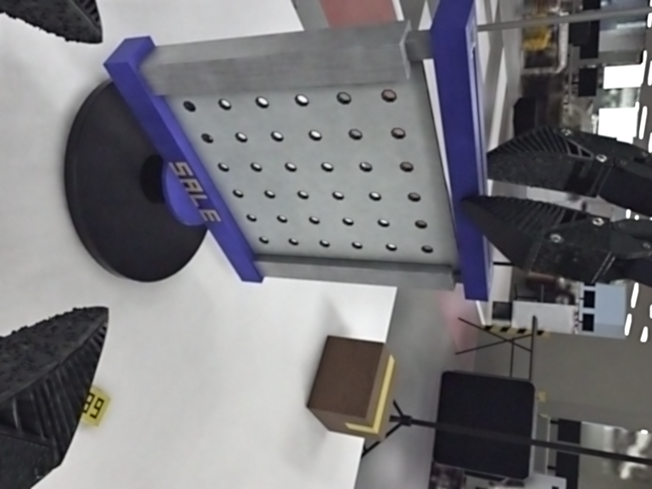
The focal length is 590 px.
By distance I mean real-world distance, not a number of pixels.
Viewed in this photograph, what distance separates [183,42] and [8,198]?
0.198 metres

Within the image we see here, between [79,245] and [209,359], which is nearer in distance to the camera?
[79,245]

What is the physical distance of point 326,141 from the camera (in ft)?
1.123

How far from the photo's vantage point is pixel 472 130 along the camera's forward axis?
291mm

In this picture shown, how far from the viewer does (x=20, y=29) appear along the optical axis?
331 mm

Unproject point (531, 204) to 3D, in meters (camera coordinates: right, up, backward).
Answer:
(0.107, 0.021, -0.306)

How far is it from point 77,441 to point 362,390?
372mm

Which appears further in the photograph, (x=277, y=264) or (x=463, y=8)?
(x=277, y=264)

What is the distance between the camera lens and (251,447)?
59.2cm

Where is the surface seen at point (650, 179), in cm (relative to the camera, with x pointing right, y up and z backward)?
(17.4, 3.5, -31.5)

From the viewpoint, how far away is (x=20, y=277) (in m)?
0.340

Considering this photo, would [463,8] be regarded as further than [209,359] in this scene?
No

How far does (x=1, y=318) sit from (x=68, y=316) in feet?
0.619

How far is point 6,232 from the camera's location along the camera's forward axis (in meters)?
0.330

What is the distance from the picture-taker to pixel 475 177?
31.5cm

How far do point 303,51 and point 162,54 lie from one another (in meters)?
0.092

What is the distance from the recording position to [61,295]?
14.45 inches
